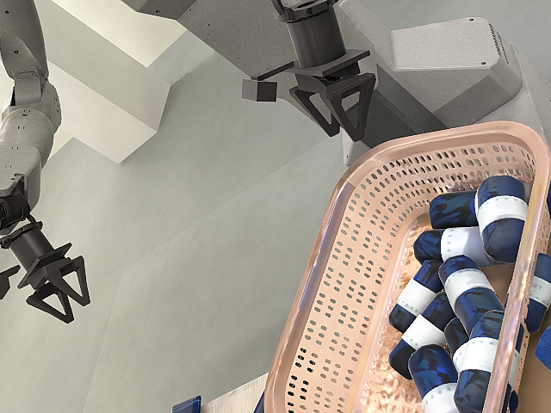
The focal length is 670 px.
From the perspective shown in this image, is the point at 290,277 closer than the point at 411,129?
No

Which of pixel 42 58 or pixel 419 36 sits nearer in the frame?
pixel 42 58

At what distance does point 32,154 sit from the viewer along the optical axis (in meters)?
1.228

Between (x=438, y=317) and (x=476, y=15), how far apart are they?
72.37 inches

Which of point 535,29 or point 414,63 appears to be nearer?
point 414,63

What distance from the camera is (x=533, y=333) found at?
66.4 cm

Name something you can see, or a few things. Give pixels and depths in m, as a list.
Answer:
- pink plastic basket [379,396]: 0.762 m
- banded roll [473,297]: 0.660 m

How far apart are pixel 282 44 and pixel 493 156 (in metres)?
0.667

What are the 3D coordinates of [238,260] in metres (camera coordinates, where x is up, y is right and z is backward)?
(-0.214, -0.145, -2.683)

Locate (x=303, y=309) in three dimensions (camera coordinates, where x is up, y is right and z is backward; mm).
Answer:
(-118, 32, -775)

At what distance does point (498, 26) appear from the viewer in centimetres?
217.3

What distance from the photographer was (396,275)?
840mm

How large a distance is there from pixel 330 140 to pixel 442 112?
1008mm

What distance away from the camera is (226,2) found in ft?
4.070

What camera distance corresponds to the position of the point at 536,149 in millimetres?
653

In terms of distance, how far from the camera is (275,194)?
107.09 inches

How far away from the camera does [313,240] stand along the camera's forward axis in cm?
236.0

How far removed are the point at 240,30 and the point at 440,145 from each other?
63.8cm
